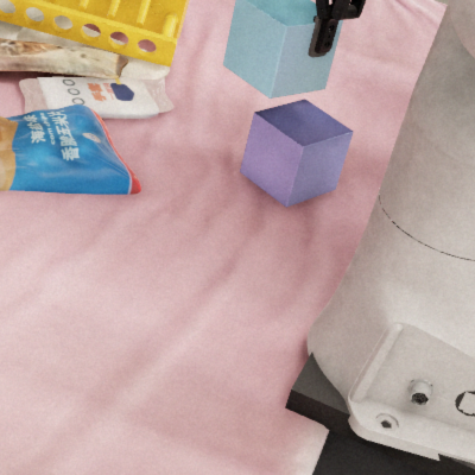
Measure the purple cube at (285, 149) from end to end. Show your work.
True size ≈ 9.5 cm
Opposite edges: (248, 138), (341, 167)
Apparent size = √((341 − 248)² + (167 − 138)²) = 97 px
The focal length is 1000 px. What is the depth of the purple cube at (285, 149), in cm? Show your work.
Distance = focal length × true size / apparent size = 1000 × 9.5 / 97 = 97.9 cm
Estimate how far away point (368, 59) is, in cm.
126.5
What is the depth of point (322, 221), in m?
0.93
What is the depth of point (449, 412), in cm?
70.1
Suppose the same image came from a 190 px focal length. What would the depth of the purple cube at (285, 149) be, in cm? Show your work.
Distance = focal length × true size / apparent size = 190 × 9.5 / 97 = 18.6 cm
